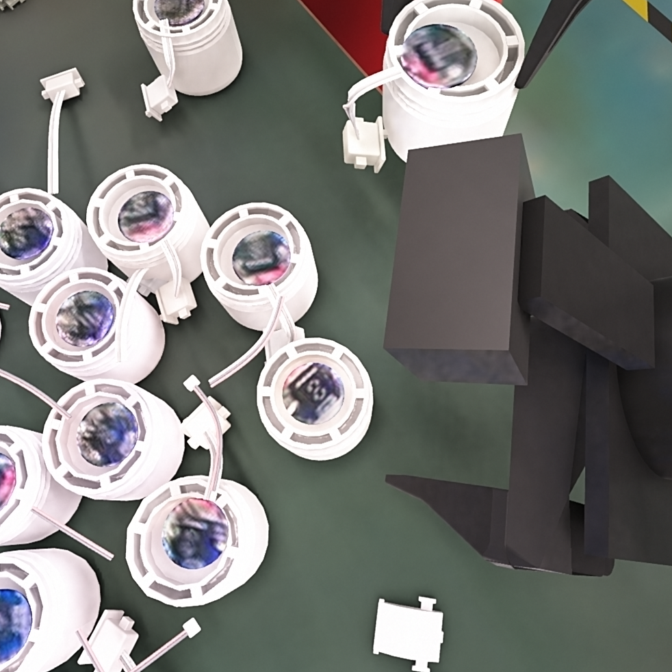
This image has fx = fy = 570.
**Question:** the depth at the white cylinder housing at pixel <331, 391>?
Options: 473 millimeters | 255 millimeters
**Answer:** 255 millimeters

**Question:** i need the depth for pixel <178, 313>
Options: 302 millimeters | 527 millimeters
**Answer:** 302 millimeters

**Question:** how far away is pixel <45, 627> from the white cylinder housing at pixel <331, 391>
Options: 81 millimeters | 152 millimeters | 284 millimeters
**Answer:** 152 millimeters

